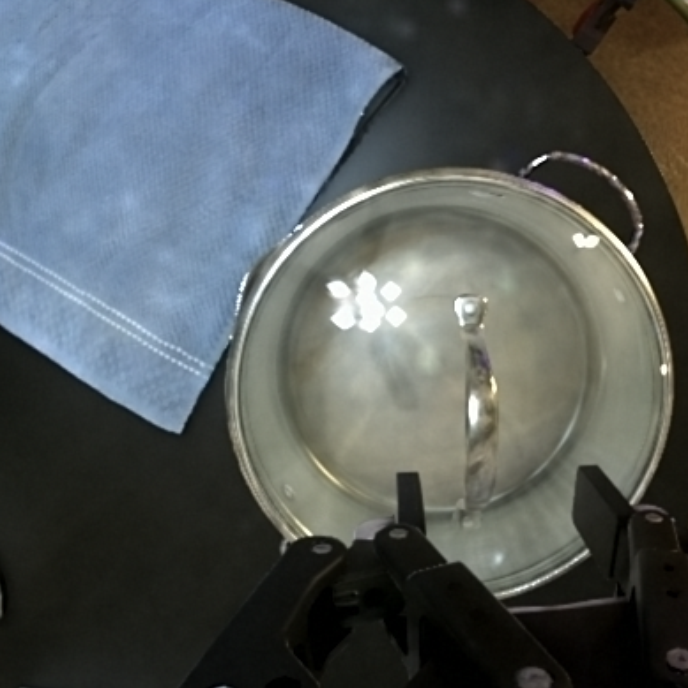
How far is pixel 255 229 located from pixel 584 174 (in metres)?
0.24

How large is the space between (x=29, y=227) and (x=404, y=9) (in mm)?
345

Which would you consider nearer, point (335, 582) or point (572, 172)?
point (335, 582)

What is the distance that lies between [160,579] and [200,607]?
47 millimetres

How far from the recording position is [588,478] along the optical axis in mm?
141

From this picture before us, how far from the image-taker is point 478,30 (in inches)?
13.11

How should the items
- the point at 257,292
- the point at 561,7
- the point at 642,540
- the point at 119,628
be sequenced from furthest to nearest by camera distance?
the point at 561,7 → the point at 119,628 → the point at 257,292 → the point at 642,540

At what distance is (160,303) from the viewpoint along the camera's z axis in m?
0.38

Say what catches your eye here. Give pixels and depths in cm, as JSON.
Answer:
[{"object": "blue towel", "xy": [154, 140], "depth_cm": 36.1}, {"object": "silver pot", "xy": [596, 167], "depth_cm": 25.2}]

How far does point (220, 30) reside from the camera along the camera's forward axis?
13.49 inches

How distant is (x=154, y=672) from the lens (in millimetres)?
447

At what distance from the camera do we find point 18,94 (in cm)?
36.0

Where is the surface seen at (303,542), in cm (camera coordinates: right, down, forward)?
(-1.0, 4.6, 11.2)

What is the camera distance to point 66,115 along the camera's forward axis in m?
0.36

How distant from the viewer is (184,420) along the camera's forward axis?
39.1 centimetres

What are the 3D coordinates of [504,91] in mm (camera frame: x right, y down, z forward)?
(113, -192, 339)

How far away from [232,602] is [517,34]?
0.54 meters

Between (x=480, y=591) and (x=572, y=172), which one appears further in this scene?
(x=572, y=172)
